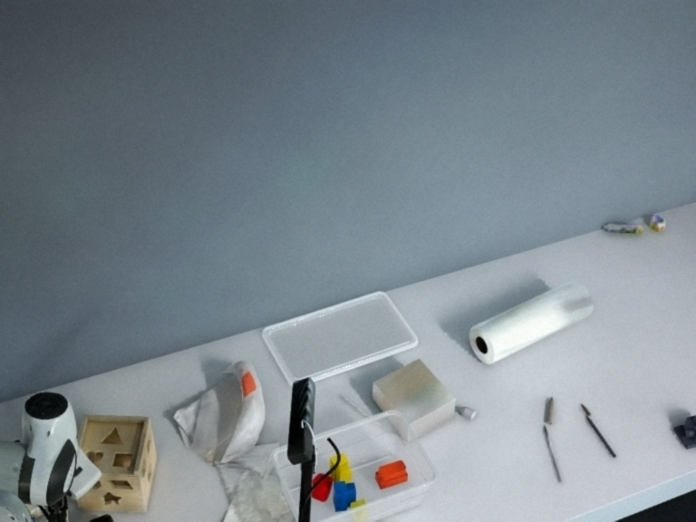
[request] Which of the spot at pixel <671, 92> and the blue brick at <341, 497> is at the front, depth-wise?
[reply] blue brick at <341, 497>
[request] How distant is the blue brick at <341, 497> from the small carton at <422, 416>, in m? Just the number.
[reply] 0.27
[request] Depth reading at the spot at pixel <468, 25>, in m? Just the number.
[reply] 2.21
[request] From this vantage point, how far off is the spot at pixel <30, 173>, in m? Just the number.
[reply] 2.01
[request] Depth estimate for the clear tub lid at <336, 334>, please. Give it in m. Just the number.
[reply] 2.54
